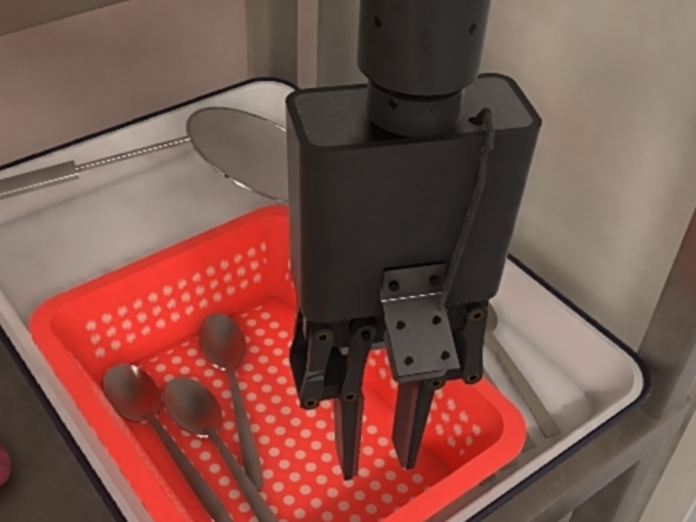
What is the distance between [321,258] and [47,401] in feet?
1.045

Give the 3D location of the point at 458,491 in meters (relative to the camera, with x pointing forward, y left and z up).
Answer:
(0.530, -0.066, -0.137)

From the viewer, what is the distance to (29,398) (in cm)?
65.6

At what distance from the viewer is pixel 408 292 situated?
385 millimetres

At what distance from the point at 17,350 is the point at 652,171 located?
0.503 metres

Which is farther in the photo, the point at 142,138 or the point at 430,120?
the point at 142,138

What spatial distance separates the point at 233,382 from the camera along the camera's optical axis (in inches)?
25.59

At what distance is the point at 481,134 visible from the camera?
34.0 cm

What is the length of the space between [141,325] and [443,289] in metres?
0.349

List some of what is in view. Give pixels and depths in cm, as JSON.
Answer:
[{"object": "small ladle", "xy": [536, 406], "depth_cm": 65.9}, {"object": "fine mesh sieve", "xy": [261, 161], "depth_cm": 79.1}, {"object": "steel spoon", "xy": [229, 350], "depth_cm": 68.6}]

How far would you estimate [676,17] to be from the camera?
0.642 metres

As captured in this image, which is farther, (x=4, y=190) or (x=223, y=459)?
(x=4, y=190)

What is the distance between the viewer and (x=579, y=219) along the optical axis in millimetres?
802

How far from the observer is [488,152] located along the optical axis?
1.115 ft

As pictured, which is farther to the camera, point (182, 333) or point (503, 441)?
point (182, 333)

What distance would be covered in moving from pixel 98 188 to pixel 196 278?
0.669 ft

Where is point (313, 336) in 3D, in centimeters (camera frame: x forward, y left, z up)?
(40.1, 1.5, -3.4)

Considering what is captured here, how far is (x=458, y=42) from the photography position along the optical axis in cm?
30.8
